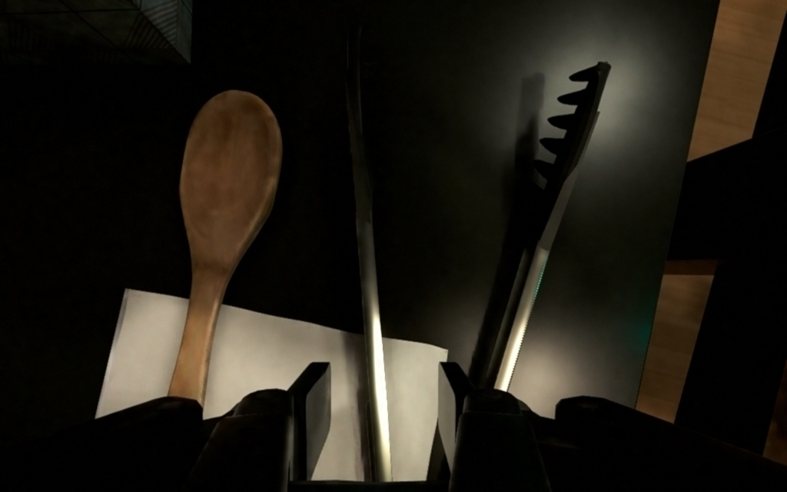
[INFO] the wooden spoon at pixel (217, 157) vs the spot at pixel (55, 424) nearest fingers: the wooden spoon
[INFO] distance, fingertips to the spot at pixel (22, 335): 198 mm
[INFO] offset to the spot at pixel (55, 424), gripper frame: 167 mm left, 37 mm down, 67 mm forward
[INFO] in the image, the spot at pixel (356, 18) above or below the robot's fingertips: above
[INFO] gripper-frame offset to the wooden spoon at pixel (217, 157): 85 mm left, 98 mm up, 59 mm forward
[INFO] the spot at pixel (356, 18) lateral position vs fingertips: 17 mm left
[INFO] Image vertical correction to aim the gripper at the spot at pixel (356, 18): up
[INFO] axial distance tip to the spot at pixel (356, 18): 69 mm
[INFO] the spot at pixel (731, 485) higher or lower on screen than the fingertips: lower
